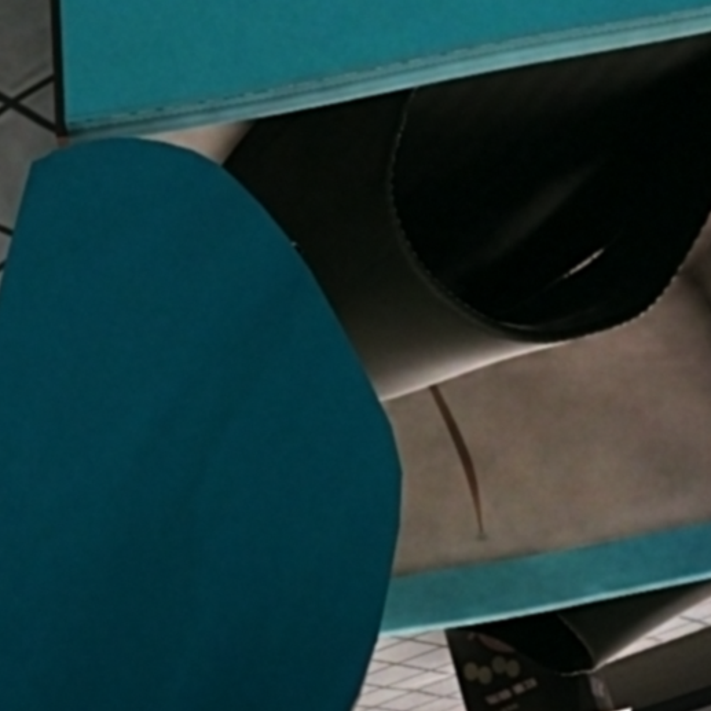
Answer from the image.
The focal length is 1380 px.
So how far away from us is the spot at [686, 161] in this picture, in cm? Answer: 34.5 centimetres
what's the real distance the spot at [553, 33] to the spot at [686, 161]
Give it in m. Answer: 0.180 metres
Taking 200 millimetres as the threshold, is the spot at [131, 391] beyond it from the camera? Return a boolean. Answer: false
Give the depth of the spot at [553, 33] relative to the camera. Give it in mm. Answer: 174 millimetres
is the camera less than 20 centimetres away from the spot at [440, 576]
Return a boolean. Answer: false
